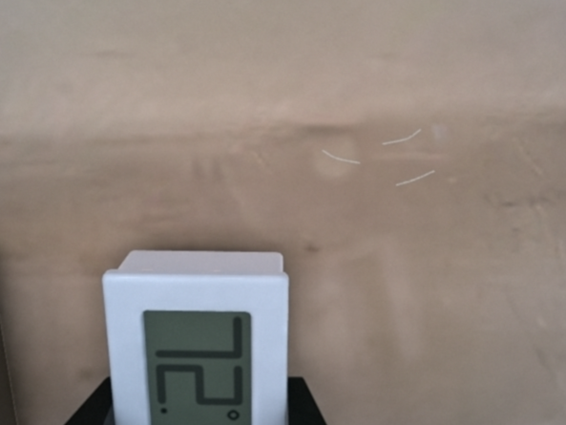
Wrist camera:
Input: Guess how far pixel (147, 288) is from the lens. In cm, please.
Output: 9.7 centimetres
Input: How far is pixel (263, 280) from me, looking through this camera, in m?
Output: 0.096 metres
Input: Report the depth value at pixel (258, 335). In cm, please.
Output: 9.9 centimetres
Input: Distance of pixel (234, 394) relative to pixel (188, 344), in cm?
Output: 1.3 centimetres
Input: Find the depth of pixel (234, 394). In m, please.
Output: 0.105 metres
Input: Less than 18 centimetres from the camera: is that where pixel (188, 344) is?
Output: Yep
